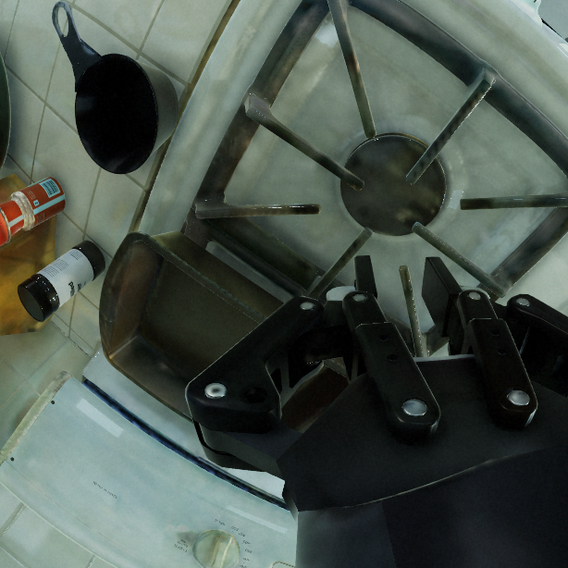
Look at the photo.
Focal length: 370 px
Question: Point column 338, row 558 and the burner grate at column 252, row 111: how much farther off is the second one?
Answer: about 0.181 m

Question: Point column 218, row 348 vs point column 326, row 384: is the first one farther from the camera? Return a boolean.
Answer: true

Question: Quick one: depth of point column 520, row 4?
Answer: about 0.174 m

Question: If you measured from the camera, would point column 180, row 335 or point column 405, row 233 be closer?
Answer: point column 405, row 233

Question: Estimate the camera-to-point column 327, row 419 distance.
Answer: about 0.083 m

